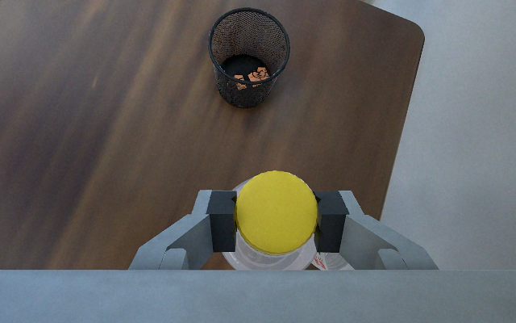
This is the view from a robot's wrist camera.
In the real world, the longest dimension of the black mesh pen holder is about 12.6 centimeters.
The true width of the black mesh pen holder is 8.8 centimeters.
